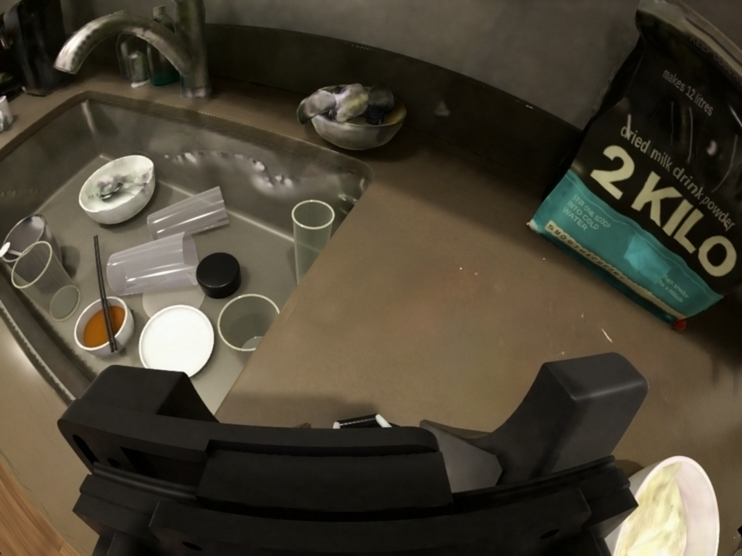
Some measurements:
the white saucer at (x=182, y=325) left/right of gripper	left
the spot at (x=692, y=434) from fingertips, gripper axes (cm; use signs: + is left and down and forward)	-39.1, +14.3, +2.0
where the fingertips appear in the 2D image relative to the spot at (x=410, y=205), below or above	below
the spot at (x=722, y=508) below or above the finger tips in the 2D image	below
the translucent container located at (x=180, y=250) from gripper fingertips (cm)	38.3
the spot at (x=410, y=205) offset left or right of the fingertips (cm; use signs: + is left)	-5.6
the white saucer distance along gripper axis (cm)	26.4
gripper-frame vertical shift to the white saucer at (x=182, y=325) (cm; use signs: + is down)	+10.8
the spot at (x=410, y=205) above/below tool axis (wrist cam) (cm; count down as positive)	-5.3
